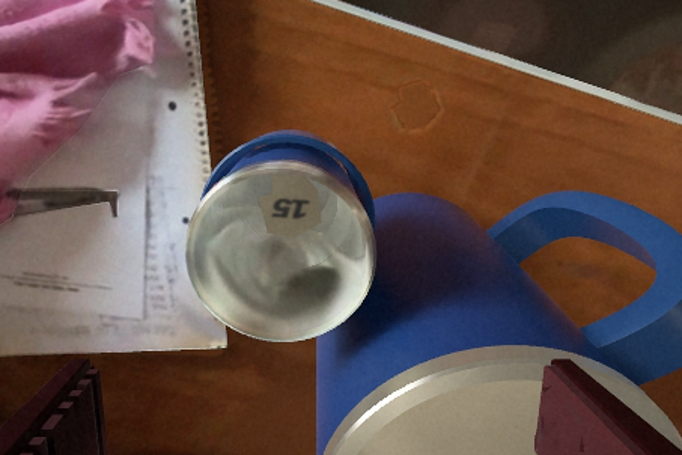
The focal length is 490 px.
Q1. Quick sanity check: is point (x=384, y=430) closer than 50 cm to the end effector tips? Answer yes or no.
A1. yes

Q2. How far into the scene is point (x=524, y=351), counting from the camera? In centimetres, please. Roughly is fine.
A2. 15

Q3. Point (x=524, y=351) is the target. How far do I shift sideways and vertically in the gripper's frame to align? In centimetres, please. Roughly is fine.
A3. right by 7; down by 1

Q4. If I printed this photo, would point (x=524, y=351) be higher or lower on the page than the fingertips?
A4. higher

